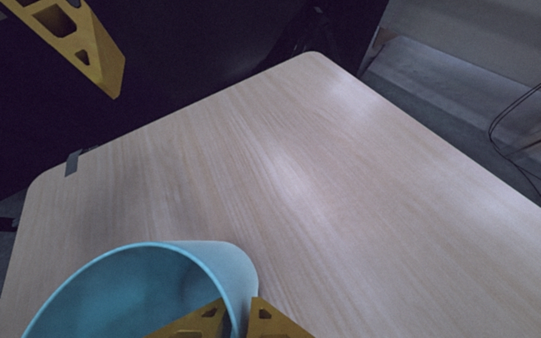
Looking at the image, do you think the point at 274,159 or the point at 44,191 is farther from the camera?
the point at 44,191

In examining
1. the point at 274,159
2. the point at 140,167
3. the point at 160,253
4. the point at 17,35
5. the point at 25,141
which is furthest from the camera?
the point at 25,141

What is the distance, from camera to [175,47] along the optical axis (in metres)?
1.02

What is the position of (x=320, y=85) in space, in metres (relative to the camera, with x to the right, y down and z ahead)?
(0.095, -0.158, 0.305)

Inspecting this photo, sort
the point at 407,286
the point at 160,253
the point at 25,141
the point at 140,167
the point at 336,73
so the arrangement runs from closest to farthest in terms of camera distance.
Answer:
the point at 160,253 < the point at 407,286 < the point at 140,167 < the point at 336,73 < the point at 25,141

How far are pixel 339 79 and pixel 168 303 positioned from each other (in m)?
0.39

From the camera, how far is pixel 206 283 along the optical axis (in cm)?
14.9

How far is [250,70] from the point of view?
4.286ft

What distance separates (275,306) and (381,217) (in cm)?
15.3

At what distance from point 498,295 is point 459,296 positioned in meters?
0.03

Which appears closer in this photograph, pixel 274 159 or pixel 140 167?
pixel 274 159

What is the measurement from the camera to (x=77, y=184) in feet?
0.88

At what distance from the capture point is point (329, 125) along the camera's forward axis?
26.0 cm

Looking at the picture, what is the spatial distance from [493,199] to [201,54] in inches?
53.89

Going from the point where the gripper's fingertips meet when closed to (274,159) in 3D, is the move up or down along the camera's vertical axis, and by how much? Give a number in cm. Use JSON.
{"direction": "up", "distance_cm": 8.0}

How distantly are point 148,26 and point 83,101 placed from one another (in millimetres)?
581

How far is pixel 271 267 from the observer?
181 mm

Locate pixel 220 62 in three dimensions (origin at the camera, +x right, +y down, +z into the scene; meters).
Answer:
(-0.351, -0.755, 1.138)

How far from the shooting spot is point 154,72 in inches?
40.30

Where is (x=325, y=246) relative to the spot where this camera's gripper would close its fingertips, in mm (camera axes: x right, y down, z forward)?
(76, 23, 106)

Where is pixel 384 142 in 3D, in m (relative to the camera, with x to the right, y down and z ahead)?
(0.166, -0.038, 0.234)

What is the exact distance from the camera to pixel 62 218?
24.2 cm

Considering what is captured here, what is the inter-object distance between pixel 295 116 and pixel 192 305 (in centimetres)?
27.5

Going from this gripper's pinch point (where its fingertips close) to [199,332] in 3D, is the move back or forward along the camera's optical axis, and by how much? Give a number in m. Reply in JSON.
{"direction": "back", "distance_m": 0.022}

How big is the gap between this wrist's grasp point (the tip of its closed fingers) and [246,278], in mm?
24

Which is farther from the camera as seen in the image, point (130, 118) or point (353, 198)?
point (130, 118)

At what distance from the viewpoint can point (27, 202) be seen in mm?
264
